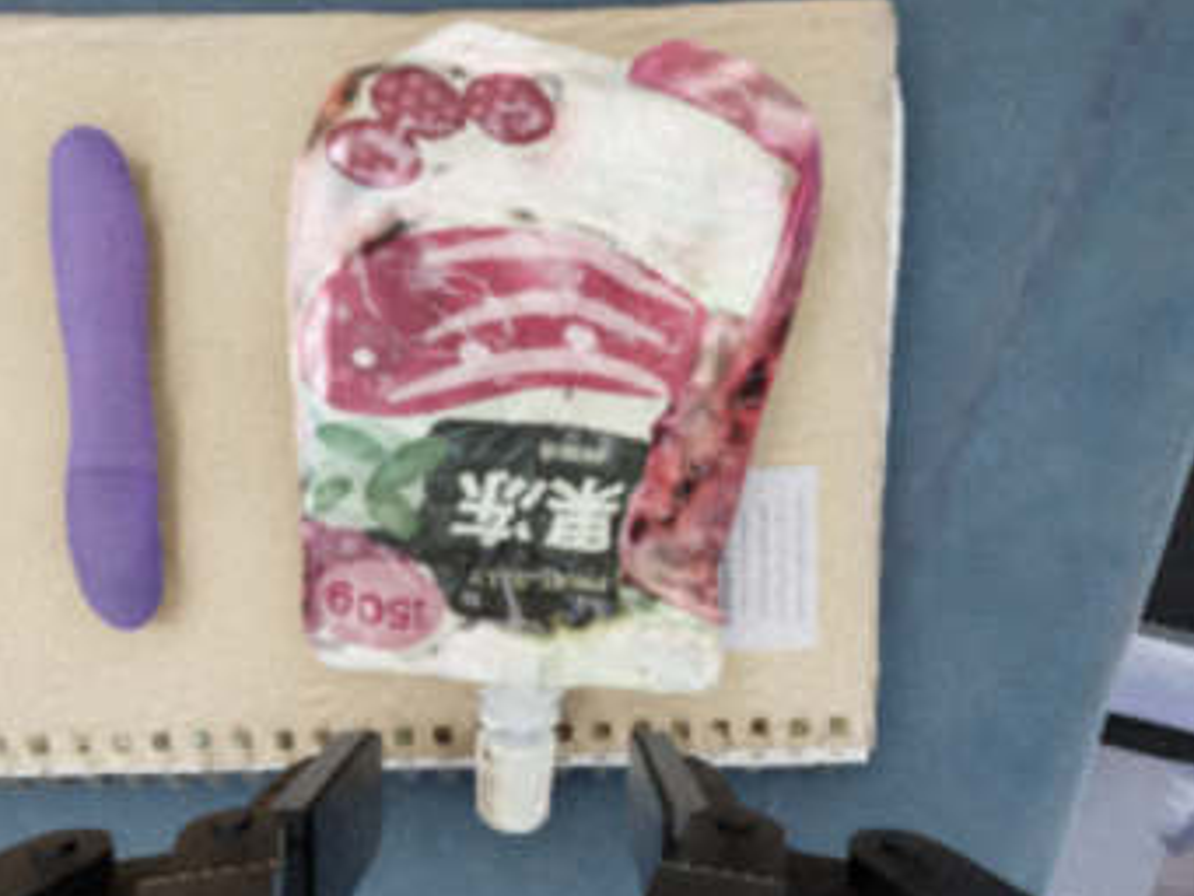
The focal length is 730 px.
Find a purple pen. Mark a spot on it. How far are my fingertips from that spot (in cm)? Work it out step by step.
Where the fingertips would meet: at (503, 794), depth ≈ 13.2 cm
Purple pen: at (85, 155), depth ≈ 13.0 cm
Forward = object depth - fingertip depth = 13.0 - 13.2 = -0.2 cm
Right of the fingertips ≈ -7.5 cm
Down from the fingertips ≈ -11.4 cm
Distance = √(forward² + right² + down²) = √((-0.2)² + (-7.5)² + (-11.4)²) = 13.6 cm
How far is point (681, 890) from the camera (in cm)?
6.7
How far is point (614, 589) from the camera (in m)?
0.143
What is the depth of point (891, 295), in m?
0.151
